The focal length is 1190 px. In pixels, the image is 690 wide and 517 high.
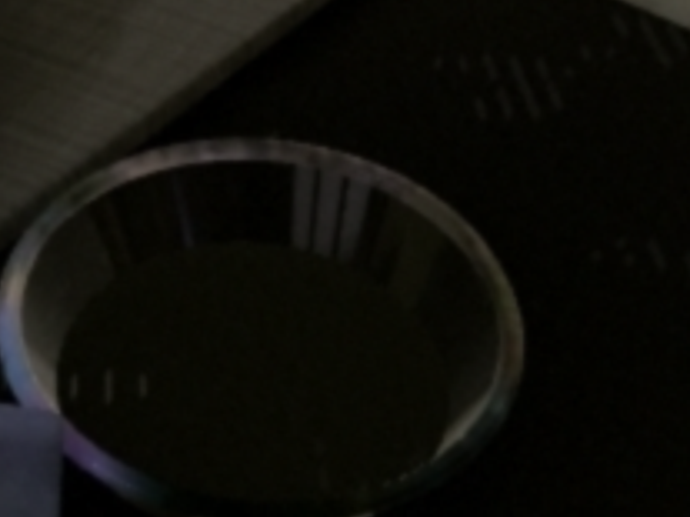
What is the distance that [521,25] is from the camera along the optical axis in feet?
1.117

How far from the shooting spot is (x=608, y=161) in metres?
0.299

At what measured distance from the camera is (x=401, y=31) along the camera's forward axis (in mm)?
330

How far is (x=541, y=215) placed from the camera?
0.280 metres

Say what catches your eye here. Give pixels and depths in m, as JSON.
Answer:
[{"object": "shallow round container", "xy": [341, 275], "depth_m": 0.256}]

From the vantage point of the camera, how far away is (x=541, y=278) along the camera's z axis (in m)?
0.264
